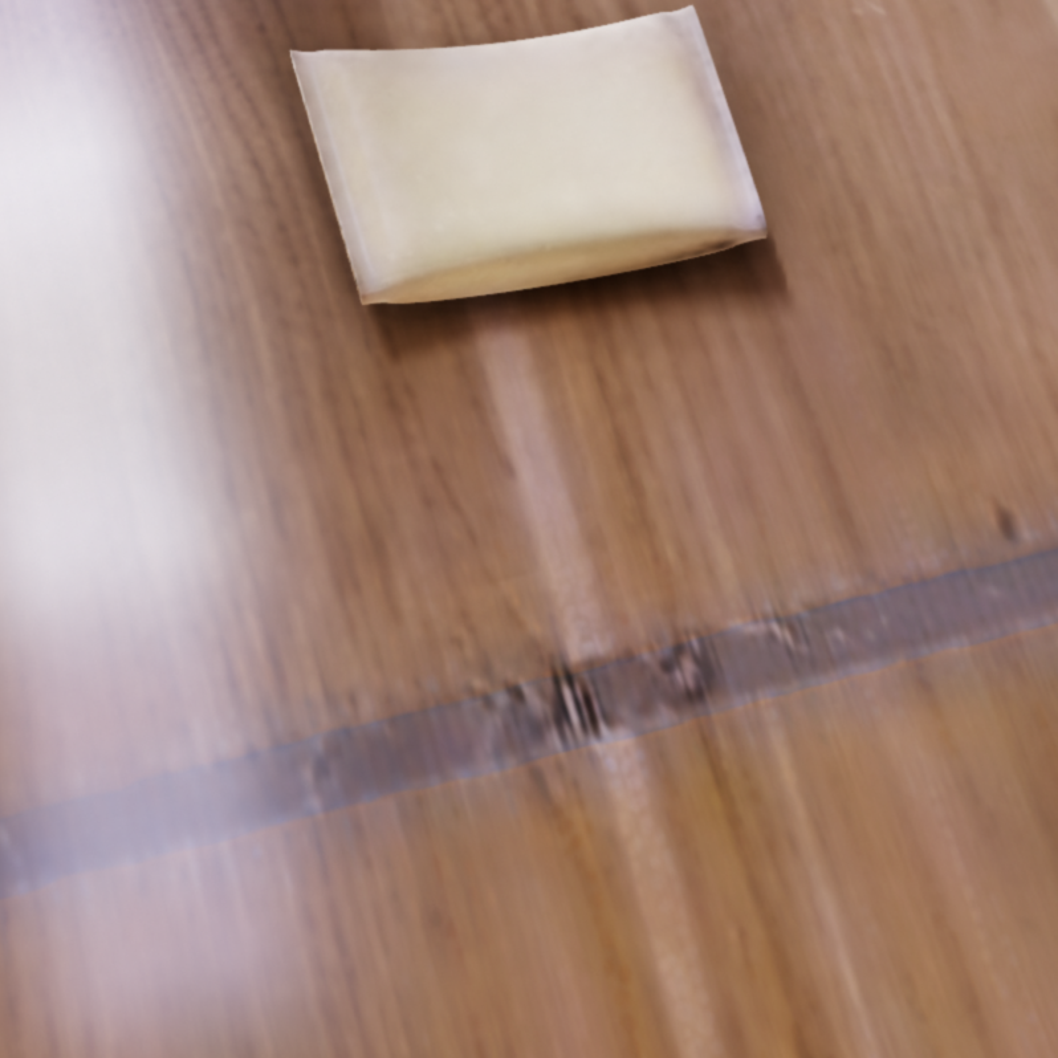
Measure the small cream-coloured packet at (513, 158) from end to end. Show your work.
Actual size: about 10.6 cm
Edges: (326, 180), (737, 133)
Apparent size = sqrt((737 - 326)^2 + (180 - 133)^2) = 414 px
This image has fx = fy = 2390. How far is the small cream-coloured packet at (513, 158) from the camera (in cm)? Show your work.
Depth = focal length * actual size / apparent size = 2390 * 10.6 / 414 = 61.2 cm
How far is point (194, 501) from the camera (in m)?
0.599
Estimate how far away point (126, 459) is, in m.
0.606
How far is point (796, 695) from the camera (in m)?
0.568
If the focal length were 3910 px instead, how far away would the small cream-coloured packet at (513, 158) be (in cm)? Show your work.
Depth = focal length * actual size / apparent size = 3910 * 10.6 / 414 = 100.1 cm
